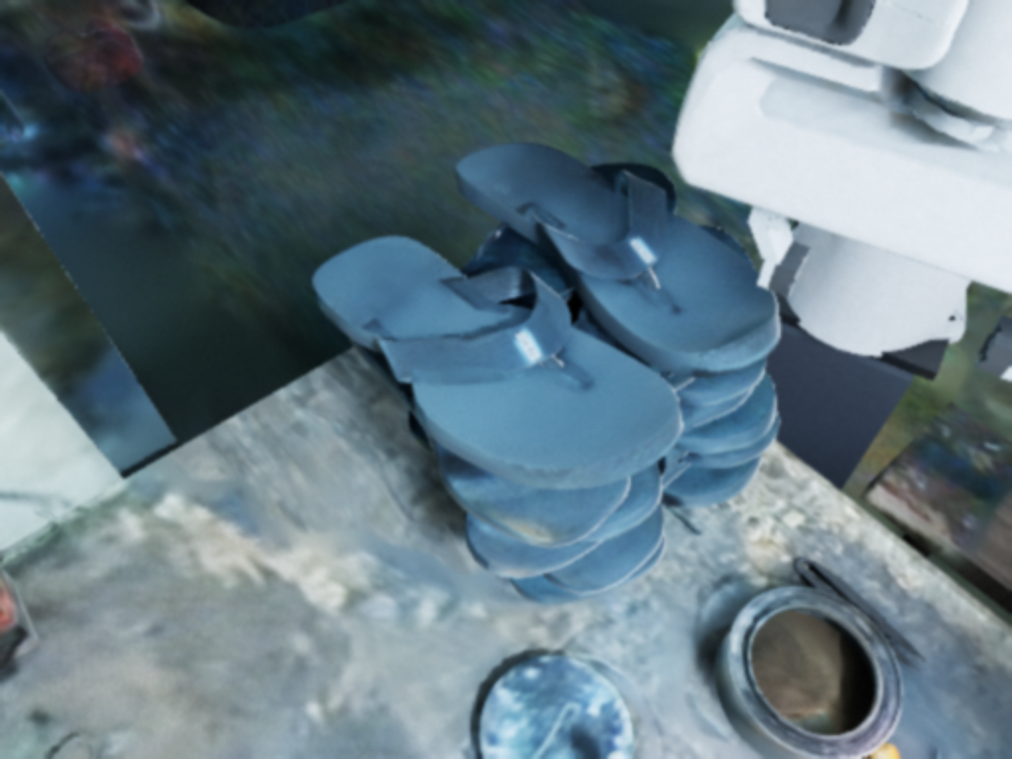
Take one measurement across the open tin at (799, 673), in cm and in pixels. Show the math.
True span ≈ 11.5 cm
Edges: (715, 673), (900, 673)
Span in the image = 900 - 715 = 185 px
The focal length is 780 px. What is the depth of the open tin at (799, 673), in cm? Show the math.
Depth = focal length * true span / span in the image = 780 * 11.5 / 185 = 48.5 cm
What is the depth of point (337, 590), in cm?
58.3
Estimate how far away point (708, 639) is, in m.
0.556
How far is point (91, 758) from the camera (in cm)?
51.1
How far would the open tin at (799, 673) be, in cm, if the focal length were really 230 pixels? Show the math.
Depth = focal length * true span / span in the image = 230 * 11.5 / 185 = 14.3 cm
